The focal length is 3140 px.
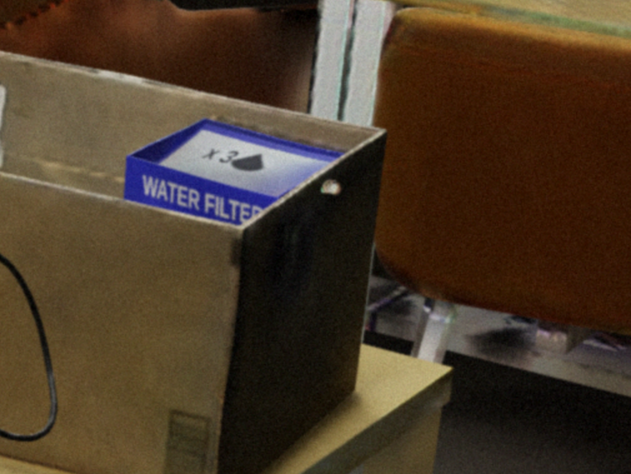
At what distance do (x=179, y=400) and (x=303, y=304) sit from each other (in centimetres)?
18.8

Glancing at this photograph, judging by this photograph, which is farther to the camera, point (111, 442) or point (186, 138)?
point (186, 138)

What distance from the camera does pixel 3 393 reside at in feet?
9.03

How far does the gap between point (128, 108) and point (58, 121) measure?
0.08m

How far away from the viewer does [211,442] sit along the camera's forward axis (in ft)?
8.83

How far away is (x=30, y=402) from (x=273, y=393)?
0.22 m

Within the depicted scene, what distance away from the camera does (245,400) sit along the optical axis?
2.73m

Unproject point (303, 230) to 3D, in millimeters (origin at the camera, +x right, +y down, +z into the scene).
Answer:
(-11, -6, 2784)

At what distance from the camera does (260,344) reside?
2.74 metres

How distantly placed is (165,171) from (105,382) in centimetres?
21.7

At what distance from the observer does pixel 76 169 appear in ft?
10.10

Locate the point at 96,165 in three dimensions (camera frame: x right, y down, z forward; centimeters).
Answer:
(-21.3, -7.0, 307.1)

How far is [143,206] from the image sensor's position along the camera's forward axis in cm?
266.5

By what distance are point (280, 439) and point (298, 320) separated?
4.40 inches

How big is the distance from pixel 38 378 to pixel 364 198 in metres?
0.38

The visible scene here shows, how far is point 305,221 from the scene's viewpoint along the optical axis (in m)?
2.79

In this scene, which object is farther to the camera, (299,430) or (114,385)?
(299,430)

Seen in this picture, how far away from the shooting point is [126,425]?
8.915 ft

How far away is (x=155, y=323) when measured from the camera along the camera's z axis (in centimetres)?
268.4

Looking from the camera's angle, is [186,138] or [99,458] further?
[186,138]

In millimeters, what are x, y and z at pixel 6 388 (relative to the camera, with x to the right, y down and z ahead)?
(-270, 132, 2751)
